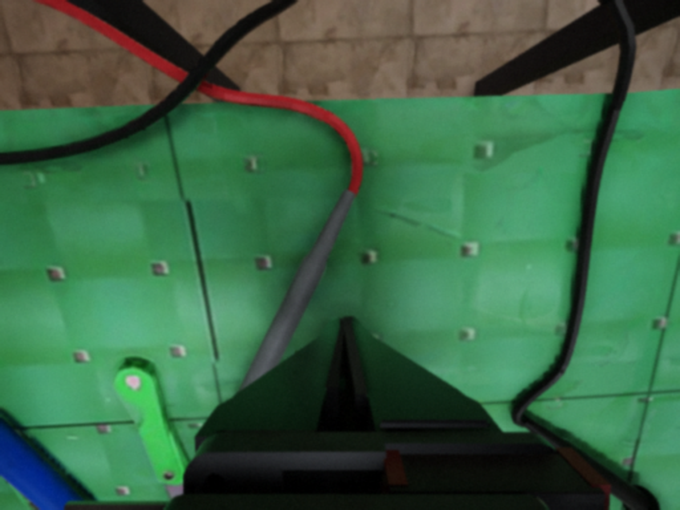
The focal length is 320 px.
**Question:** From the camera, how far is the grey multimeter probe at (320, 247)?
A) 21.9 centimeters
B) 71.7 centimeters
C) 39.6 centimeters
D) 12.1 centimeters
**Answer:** D

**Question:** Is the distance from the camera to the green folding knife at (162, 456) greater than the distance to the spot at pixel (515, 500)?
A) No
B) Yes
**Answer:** B

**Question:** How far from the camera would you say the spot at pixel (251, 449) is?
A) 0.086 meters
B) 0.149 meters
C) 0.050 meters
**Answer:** C

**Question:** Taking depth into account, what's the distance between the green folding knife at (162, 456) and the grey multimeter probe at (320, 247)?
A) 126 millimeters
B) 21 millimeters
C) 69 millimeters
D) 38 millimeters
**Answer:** A

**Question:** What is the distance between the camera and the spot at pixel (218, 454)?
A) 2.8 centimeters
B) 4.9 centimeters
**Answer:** B

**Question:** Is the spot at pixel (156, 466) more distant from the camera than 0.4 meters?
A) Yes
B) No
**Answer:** B

